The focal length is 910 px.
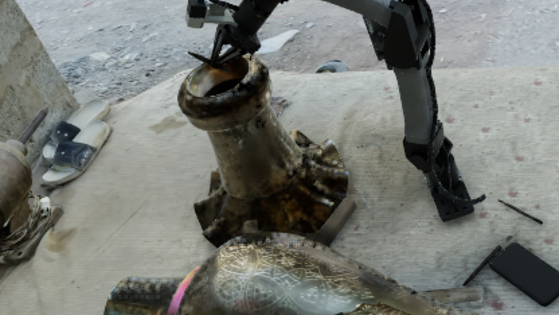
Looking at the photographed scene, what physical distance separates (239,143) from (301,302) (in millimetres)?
545

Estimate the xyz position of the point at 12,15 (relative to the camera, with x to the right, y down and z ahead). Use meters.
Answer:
(-0.678, -0.361, 2.363)

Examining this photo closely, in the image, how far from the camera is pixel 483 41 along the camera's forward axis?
2.858 metres

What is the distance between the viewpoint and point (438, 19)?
306.2cm

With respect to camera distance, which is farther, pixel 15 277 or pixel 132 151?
pixel 132 151

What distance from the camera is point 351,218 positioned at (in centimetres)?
190.7

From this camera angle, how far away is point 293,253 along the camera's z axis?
144.4cm

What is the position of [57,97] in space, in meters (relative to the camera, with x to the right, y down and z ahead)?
(-0.602, -0.162, 2.512)

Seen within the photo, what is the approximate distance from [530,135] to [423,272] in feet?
1.339

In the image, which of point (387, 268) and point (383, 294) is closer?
point (383, 294)

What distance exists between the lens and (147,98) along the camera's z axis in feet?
8.252

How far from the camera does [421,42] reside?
161.4cm

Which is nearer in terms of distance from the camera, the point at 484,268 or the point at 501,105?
the point at 484,268

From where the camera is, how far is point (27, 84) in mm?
2409

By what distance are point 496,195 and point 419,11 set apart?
440mm

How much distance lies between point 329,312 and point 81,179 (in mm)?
1139

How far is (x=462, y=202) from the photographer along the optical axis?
1745 mm
